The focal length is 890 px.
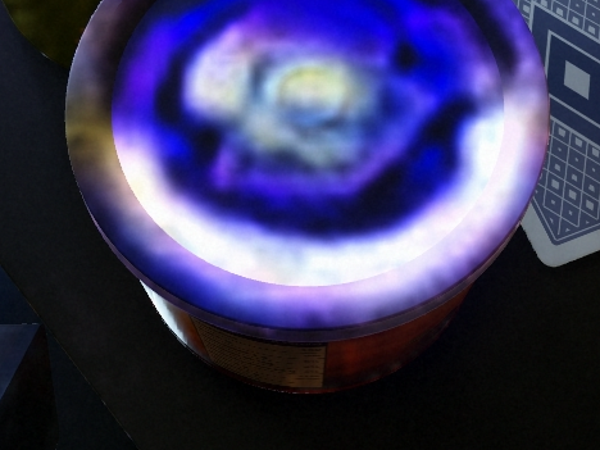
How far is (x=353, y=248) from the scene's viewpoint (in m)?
0.151

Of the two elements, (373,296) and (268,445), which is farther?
(268,445)

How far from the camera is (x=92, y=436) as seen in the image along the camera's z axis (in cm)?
48.5

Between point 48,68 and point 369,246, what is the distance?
0.124 metres

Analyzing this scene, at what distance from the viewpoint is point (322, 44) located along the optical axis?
0.164m

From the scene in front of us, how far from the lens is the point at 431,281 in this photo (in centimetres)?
14.7

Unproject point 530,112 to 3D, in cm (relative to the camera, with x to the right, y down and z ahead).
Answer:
(4.1, -2.0, 15.8)

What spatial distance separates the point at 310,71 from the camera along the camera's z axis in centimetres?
16.2

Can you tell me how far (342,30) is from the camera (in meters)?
0.165

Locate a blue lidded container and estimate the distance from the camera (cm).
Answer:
(264, 149), 15.7 cm

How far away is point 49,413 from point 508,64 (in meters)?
0.099

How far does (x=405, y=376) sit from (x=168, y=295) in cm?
7.7

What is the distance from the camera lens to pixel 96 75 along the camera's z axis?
16.1 centimetres

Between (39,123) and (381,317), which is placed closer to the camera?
(381,317)

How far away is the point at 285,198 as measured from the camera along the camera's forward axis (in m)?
0.154

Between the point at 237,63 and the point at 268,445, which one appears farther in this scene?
the point at 268,445

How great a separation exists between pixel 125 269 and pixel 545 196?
0.105 metres

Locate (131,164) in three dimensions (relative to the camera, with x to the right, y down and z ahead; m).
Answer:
(-0.030, -0.011, 0.156)
